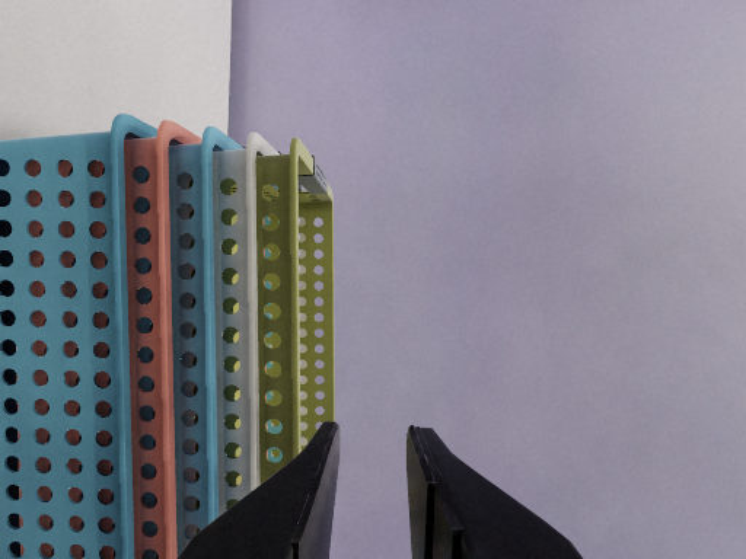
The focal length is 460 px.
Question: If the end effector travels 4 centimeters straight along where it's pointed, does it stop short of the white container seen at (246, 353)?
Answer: yes

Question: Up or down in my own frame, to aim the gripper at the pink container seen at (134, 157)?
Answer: up

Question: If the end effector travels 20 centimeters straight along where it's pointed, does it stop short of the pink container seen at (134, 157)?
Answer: no

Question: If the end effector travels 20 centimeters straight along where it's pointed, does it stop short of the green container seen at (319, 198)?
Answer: yes

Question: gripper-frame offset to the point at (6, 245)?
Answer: 18.2 centimeters to the left; 8.2 centimeters up; 6.3 centimeters forward

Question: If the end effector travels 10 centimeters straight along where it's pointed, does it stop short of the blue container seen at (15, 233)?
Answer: no

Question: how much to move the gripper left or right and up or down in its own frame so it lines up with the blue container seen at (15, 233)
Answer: 17.7 centimeters to the left; 8.8 centimeters up

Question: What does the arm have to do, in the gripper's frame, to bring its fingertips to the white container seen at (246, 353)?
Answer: 6.4 centimeters to the left; 2.8 centimeters up; 6.6 centimeters forward

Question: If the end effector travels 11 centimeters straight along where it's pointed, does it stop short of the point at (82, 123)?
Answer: yes

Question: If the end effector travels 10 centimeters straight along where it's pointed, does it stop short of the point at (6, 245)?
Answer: no

